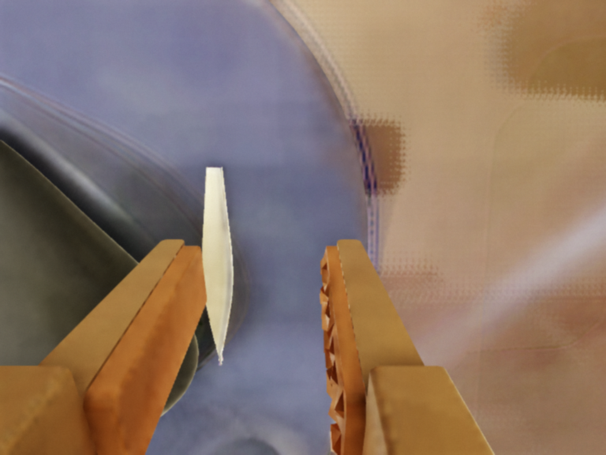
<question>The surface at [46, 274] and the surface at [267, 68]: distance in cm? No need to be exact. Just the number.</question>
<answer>8</answer>
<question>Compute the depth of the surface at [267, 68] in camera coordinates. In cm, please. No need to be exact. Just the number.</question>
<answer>10</answer>
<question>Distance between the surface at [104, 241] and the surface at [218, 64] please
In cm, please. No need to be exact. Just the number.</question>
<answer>6</answer>
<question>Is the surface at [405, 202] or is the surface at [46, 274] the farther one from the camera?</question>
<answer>surface at [405, 202]</answer>
